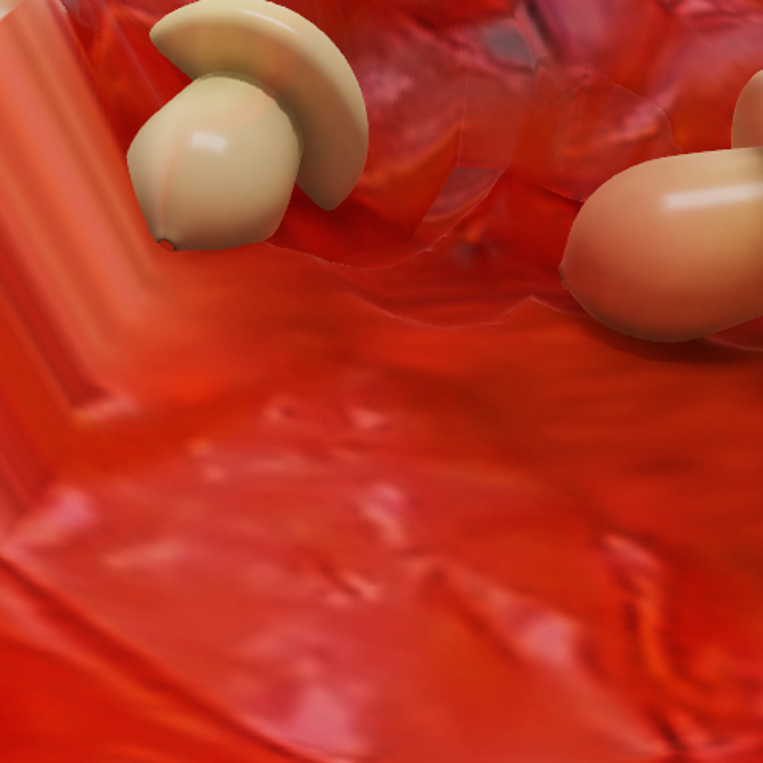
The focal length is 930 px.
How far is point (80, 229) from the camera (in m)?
0.181
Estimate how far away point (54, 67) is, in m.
0.185
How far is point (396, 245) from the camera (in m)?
0.266
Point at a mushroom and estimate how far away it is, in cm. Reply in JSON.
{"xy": [239, 53], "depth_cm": 22.9}
